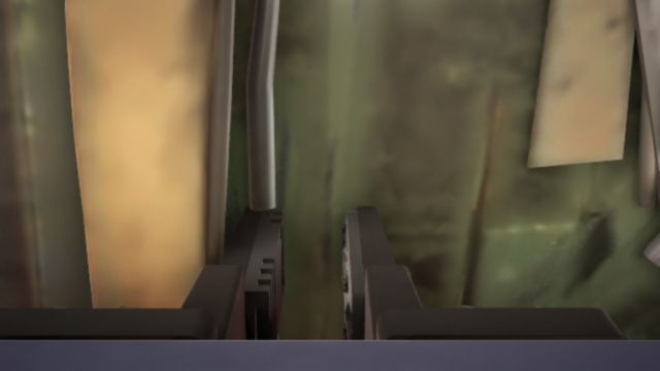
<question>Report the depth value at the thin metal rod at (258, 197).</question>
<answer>about 5.6 in</answer>
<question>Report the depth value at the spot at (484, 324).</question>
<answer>about 3.1 in</answer>
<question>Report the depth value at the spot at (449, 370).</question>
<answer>about 2.5 in</answer>
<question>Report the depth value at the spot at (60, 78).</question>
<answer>about 4.8 in</answer>
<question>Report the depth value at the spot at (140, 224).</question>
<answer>about 4.7 in</answer>
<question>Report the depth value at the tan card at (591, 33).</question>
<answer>about 5.4 in</answer>
